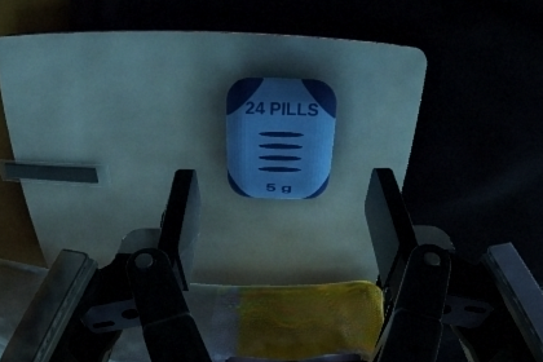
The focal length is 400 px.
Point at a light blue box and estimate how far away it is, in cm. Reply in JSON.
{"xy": [270, 138], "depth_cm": 14.8}
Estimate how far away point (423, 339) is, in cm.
7.2
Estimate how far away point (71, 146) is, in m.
0.176
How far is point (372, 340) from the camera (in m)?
0.162
